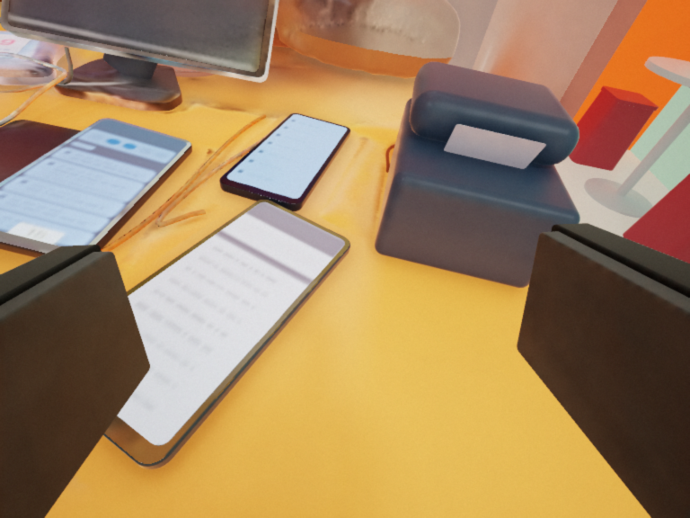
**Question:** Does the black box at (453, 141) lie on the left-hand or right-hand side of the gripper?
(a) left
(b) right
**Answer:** b

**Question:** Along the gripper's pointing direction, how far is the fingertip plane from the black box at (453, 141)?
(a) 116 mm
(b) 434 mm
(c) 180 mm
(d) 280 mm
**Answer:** c

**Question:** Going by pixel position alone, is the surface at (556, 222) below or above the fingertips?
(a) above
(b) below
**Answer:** a

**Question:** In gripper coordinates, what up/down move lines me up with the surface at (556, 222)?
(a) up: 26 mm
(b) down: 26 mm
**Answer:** b

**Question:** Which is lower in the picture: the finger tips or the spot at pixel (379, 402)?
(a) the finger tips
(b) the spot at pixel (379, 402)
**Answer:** b

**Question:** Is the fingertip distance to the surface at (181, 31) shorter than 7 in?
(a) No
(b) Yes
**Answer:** a

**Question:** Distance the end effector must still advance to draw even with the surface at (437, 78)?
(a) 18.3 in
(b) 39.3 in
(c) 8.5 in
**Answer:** c

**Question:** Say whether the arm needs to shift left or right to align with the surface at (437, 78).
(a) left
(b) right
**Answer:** b

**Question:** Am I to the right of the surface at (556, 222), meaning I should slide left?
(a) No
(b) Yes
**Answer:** a

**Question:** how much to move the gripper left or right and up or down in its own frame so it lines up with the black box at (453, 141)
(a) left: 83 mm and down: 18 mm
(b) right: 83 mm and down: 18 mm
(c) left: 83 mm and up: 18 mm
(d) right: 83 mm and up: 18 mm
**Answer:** d

